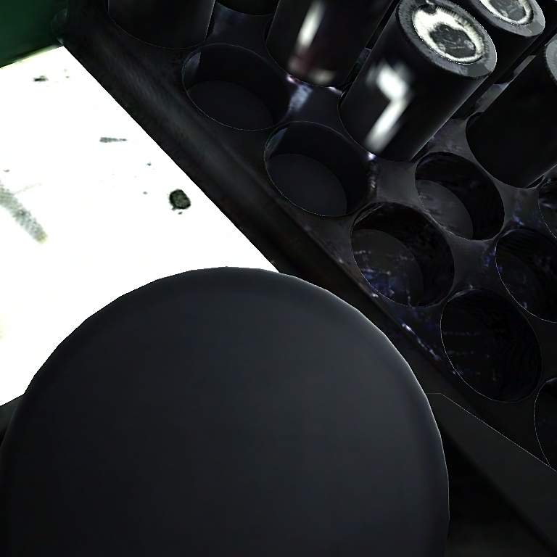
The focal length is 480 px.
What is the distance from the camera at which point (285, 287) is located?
2.49 inches

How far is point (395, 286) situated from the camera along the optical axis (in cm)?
29.3

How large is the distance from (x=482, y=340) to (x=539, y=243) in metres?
0.082

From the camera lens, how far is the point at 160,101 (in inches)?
10.77

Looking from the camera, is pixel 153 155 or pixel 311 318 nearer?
pixel 311 318

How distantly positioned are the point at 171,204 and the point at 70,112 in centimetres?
7.9

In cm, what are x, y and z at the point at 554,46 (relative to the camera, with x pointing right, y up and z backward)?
(16.3, 13.7, -28.5)

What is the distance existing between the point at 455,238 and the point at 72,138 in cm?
22.7

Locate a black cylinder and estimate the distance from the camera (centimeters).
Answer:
[456,61], 24.9 centimeters

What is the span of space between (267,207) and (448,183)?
15.0 cm

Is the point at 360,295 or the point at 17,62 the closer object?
the point at 360,295

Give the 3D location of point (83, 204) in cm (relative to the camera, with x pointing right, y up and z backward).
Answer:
(-10.2, 3.9, -25.3)

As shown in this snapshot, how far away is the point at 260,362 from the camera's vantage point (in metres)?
0.059

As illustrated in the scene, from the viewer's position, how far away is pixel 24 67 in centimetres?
27.6

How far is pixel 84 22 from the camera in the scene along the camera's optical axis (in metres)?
0.280

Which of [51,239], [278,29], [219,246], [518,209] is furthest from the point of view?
[518,209]

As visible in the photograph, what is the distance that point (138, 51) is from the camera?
26.9 centimetres

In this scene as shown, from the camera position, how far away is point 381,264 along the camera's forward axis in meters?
0.297
